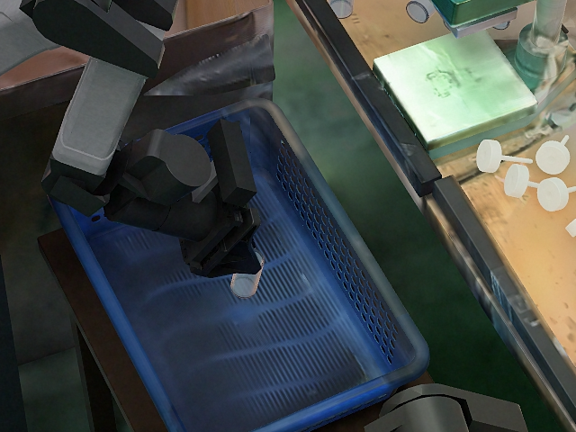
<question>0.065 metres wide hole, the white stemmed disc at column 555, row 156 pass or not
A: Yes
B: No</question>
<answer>A</answer>
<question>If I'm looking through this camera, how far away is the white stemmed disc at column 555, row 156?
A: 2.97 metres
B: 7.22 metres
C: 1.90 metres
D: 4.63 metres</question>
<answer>C</answer>
